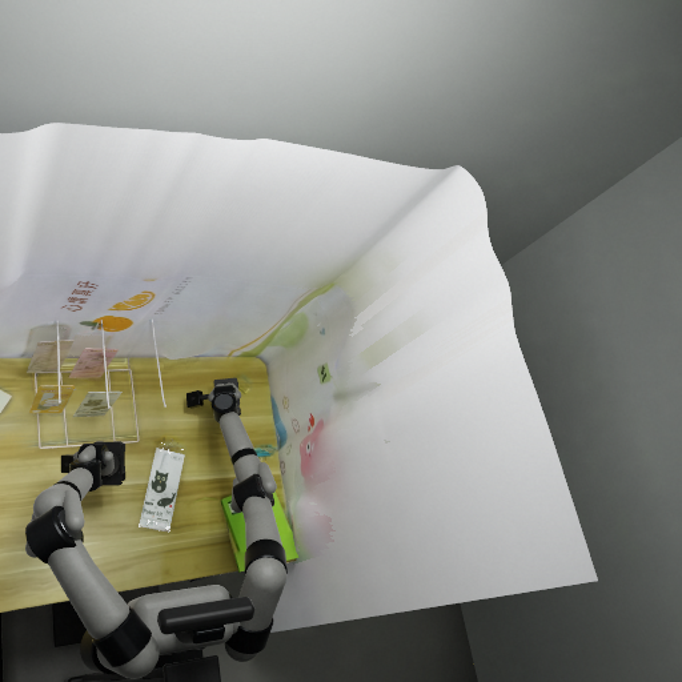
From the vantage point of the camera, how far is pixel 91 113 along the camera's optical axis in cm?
169.4

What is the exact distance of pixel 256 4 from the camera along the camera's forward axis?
1486mm

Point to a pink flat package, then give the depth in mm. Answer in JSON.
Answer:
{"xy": [95, 370], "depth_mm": 2096}

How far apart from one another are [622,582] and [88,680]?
1626 mm

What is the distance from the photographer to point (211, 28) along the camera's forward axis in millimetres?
1523

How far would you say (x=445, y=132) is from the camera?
204.2 centimetres

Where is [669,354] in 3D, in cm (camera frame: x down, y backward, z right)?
(4.1, -237.4, 96.3)

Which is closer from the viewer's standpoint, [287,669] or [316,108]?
[316,108]

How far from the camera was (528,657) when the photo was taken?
9.658 feet

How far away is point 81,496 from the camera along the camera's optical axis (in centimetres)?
160.5

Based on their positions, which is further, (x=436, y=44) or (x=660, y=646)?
(x=660, y=646)

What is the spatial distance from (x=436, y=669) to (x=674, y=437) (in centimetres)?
139.8

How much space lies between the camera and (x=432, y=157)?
2.151 meters

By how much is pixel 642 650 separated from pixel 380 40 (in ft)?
6.447

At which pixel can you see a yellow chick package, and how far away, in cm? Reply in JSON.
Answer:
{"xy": [44, 397], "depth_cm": 192.8}

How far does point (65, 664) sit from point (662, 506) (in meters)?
1.832

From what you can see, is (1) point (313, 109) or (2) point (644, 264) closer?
(1) point (313, 109)

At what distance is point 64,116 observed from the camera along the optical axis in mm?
1685

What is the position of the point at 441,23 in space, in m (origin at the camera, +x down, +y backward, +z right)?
(-0.643, -1.638, 0.203)
